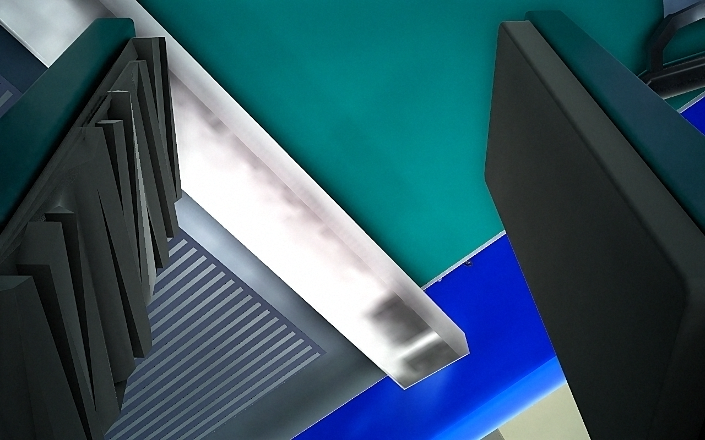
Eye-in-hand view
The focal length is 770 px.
From where the picture was taken, pixel column 271, row 139 is about 112 millimetres away.
The estimated depth of pixel column 532, row 54 from the camera is 71 millimetres.
The camera's distance to pixel column 259, row 67 comes out to 109 millimetres.
Pixel column 340, row 137 sits 115 millimetres from the camera.
In camera coordinates, pixel column 185, row 337 has a depth of 125 millimetres.
The estimated distance from pixel column 262, row 25 to pixel column 532, row 54 is 47 millimetres.
In this image, the depth of pixel column 262, row 25 is roughly 106 millimetres.
